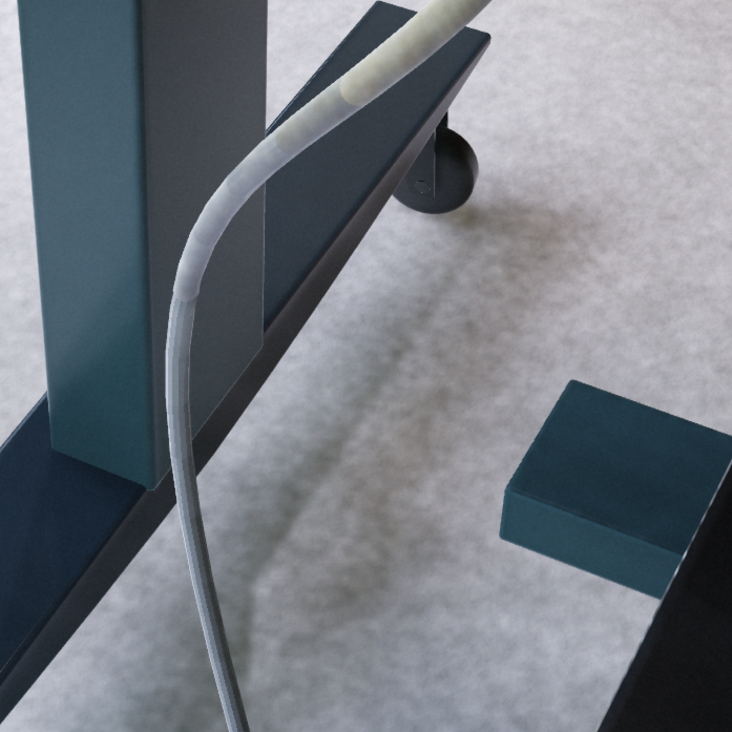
(1) How far is the spot at 348,332 from me, looking through this camera? Give it in centimetres.
Solution: 116.3 cm or so.
(2) Tell me how far into the scene the spot at 622,571 sits, measured from the camera. Give it in centimetres.
Solution: That's 87.2 cm.
(3) Say the depth of the spot at 225,277. Give it in centimetres.
Solution: 92.0 cm from the camera.
(4) Tell me the distance from the viewpoint to the spot at 235,243. Give it in centimetres.
Solution: 91.8 cm from the camera.
(5) What distance is there between the spot at 225,277 and the spot at 1,4? Give it in centimetres.
Solution: The distance is about 49.3 cm.
(6) For this image, determine the depth of the spot at 683,492. Give it in centimetres.
Solution: About 87.4 cm from the camera.
(7) Okay, the spot at 1,4 versus the spot at 349,497: which one's closer to the camera?
Solution: I'd say the spot at 349,497.
